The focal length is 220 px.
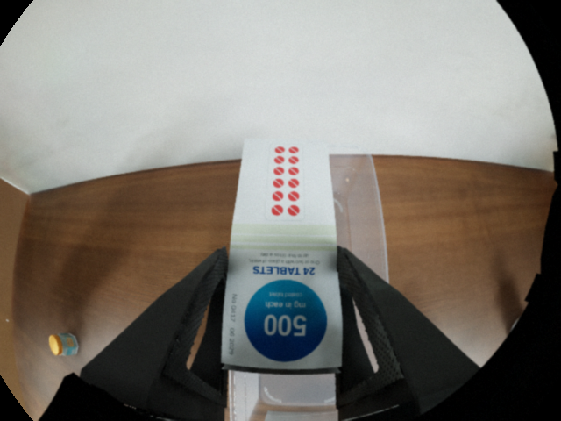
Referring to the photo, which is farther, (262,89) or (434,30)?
(262,89)

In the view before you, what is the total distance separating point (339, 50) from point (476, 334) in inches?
16.47

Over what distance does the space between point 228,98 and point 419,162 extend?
306 mm

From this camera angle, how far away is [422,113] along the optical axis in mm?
230

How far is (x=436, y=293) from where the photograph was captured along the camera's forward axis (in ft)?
0.800

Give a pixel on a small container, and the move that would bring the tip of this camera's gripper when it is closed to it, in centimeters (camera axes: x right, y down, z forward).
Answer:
(70, 348), offset (-38.4, 23.0, 11.8)

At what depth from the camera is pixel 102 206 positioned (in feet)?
1.111

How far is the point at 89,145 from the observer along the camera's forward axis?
0.265 m

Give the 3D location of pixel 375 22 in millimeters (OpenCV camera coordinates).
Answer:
(82, -162, 132)

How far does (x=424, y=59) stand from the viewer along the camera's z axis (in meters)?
0.156

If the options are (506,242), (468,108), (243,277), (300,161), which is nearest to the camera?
(243,277)

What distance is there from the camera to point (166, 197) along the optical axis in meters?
0.330

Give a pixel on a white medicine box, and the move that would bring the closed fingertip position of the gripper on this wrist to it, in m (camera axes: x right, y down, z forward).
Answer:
(286, 280), offset (0.002, 0.006, -0.014)

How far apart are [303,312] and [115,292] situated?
13.93 inches

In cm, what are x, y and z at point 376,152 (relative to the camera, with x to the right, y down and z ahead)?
(15.0, -9.1, 32.0)

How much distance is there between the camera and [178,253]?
0.296 meters

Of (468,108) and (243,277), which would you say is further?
(468,108)

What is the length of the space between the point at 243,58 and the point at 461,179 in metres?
0.383

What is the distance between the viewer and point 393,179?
309mm
